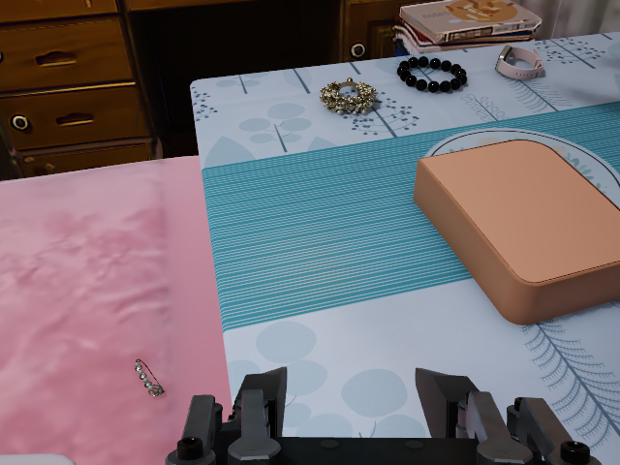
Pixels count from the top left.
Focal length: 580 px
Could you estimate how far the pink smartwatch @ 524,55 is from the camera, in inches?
It's 31.9 in away.
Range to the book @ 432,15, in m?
The book @ 432,15 sits about 1.226 m away.
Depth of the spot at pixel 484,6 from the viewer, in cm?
The depth is 125.8 cm.
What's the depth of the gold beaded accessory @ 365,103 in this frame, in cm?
Roughly 71.0 cm from the viewpoint.
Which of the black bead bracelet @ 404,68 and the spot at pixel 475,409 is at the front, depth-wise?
It looks like the spot at pixel 475,409 is nearer.
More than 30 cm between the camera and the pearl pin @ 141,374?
Yes.
